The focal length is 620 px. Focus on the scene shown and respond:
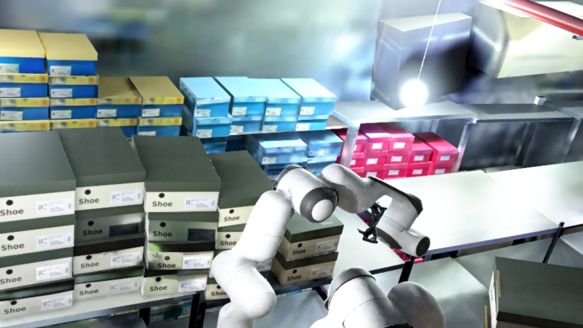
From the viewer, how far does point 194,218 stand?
2.025 m

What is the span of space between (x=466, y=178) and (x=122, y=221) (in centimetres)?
210.1

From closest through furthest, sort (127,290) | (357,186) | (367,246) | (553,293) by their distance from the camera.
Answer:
(553,293) < (357,186) < (127,290) < (367,246)

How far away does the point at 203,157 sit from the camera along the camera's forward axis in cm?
212.5

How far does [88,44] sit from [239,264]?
185.0 centimetres

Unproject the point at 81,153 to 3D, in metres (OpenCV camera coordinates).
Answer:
(-0.661, -0.032, 1.948)

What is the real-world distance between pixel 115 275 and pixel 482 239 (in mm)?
1697

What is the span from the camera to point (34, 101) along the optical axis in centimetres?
302.1

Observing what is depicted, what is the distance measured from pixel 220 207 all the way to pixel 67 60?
1.450 m

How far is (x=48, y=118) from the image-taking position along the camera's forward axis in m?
3.094

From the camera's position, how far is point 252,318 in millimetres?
1761

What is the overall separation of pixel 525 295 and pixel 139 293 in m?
1.273

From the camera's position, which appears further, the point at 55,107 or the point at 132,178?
the point at 55,107

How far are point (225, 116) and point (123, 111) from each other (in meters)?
0.563

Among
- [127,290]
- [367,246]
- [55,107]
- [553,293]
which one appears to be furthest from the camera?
[55,107]

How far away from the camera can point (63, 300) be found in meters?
1.979

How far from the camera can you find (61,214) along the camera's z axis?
1.826 m

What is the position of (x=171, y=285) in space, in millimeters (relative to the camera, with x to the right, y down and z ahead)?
(-414, 421, 2143)

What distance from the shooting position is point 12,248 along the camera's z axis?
1.805 m

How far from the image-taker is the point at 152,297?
2.126 m

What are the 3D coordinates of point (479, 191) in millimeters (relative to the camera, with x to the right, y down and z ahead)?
(1003, 146, 3336)

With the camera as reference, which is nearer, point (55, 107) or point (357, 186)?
point (357, 186)

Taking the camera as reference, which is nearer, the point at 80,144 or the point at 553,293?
the point at 553,293
